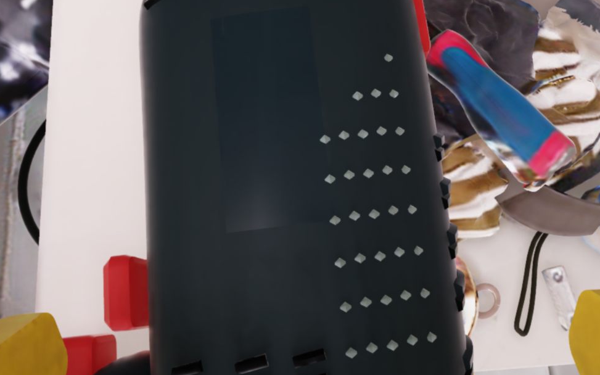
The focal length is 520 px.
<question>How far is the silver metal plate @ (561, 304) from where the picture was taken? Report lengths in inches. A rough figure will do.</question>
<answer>About 15 inches from the camera.</answer>
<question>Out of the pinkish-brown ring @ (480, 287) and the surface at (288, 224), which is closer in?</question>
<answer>The surface at (288, 224) is in front.</answer>
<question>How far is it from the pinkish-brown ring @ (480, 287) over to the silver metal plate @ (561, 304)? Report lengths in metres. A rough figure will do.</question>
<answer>Looks like 0.06 metres.</answer>
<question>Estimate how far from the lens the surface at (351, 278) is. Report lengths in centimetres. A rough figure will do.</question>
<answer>Close to 10 centimetres.</answer>
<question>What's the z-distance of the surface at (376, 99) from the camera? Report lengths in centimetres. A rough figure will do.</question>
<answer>The depth is 11 centimetres.</answer>
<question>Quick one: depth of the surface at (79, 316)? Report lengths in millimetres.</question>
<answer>149 millimetres.</answer>
